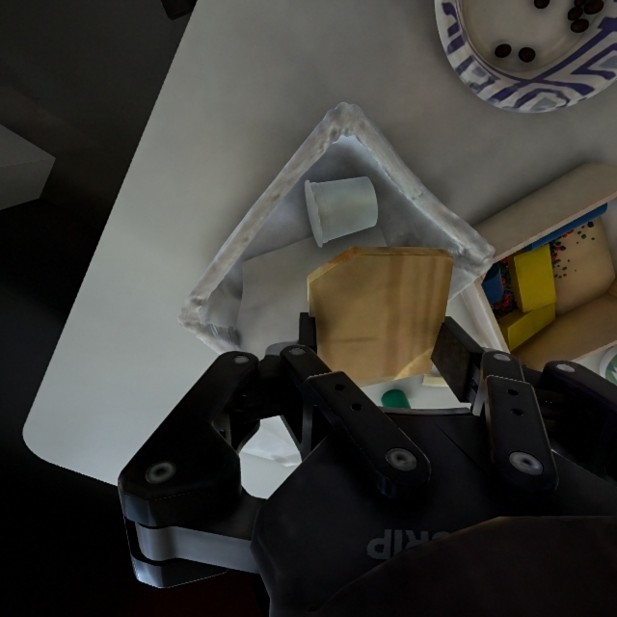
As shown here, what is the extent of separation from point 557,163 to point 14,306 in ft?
2.589

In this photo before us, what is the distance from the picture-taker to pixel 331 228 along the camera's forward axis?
0.261 metres

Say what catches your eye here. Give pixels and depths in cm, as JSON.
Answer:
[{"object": "whitish container", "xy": [358, 201], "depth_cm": 25.7}, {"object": "flat brown slab", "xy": [388, 298], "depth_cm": 15.1}]

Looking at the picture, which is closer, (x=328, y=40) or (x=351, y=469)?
(x=351, y=469)

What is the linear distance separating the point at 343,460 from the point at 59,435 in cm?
45.5

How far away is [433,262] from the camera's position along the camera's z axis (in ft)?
0.465

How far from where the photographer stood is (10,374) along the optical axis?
2.250ft

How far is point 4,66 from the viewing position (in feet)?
2.767

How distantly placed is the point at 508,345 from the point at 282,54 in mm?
306

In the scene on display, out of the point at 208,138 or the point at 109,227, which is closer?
the point at 208,138

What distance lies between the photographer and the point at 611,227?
30.3 cm

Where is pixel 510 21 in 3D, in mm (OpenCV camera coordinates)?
(139, -198, 250)

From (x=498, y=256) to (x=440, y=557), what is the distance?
26.5cm

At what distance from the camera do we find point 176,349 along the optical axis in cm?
36.5

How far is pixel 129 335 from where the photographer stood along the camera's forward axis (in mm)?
355

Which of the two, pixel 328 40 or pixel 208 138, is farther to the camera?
pixel 208 138

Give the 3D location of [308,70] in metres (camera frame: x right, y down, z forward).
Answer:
(0.000, -0.171, 0.260)

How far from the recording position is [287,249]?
1.001ft
